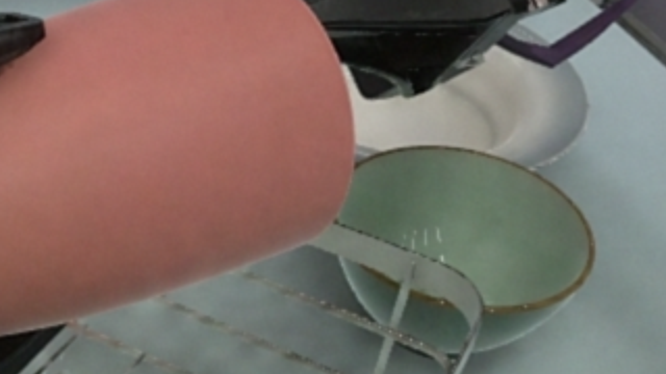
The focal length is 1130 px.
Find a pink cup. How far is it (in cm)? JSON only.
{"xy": [148, 142], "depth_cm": 24.3}
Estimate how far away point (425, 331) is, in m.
0.492
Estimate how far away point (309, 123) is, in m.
0.266
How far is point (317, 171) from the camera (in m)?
0.272
